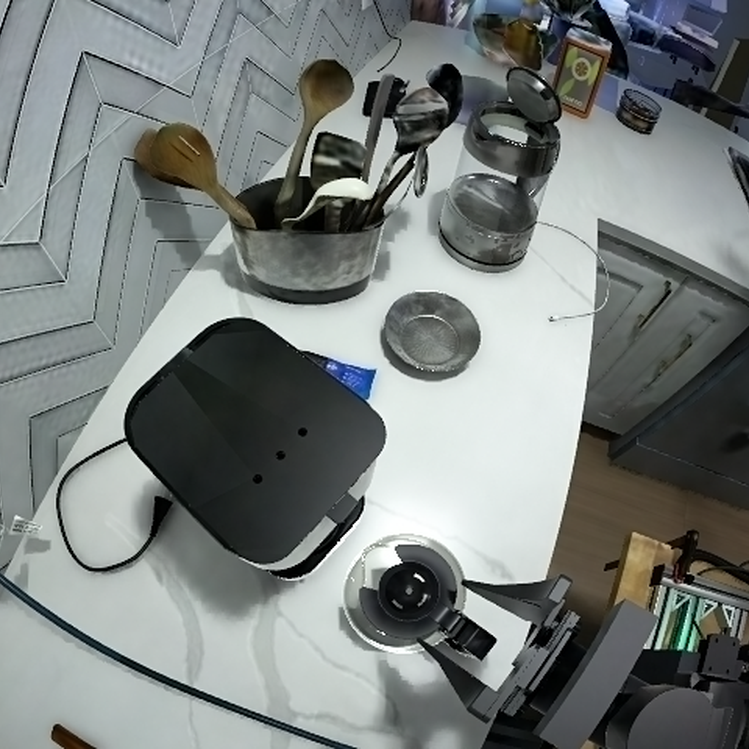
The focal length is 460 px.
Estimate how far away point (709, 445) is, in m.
1.071
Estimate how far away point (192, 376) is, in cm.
33.5
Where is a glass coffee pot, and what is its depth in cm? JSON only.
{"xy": [403, 579], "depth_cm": 39.7}
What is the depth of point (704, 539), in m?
1.248
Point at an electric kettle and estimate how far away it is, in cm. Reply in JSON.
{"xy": [493, 228], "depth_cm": 61.6}
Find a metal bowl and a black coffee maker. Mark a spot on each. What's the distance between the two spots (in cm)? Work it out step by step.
Metal bowl: pixel (433, 330), depth ~ 64.5 cm
Black coffee maker: pixel (220, 412), depth ~ 31.9 cm
Difference in the image plane ~ 24.9 cm
Depth difference = 64.5 - 31.9 = 32.6 cm
Straight-line distance = sqrt(difference in the image plane**2 + depth difference**2) = sqrt(24.9**2 + 32.6**2) = 41.0 cm
